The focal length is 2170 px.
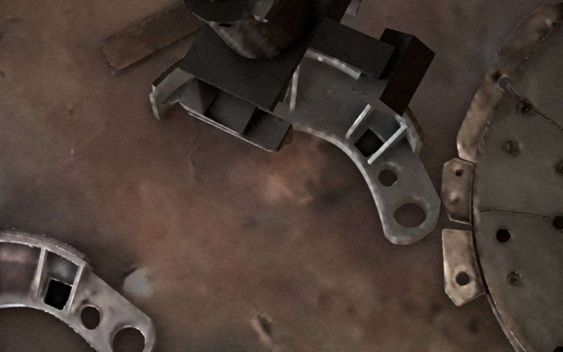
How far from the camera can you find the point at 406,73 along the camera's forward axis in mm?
1230

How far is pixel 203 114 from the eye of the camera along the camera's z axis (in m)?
1.288

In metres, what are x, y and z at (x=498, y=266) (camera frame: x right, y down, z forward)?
(0.138, 0.057, 1.375)

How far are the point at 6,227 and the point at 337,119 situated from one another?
0.225 meters

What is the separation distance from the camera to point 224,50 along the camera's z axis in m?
1.275

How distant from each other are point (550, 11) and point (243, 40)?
266 mm

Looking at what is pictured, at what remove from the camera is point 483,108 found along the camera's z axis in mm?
1408

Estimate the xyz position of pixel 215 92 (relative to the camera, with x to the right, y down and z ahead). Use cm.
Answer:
(-4.0, -5.0, 129.2)

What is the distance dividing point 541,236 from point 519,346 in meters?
0.073

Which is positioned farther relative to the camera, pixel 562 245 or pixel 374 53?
pixel 562 245

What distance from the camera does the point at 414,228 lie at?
1397 millimetres

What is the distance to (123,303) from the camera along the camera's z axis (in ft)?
4.595

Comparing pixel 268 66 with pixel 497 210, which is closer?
pixel 268 66

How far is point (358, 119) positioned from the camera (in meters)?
1.398

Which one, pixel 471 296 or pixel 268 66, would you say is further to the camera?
pixel 471 296

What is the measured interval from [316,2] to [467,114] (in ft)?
0.605

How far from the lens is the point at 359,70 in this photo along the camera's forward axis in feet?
4.040
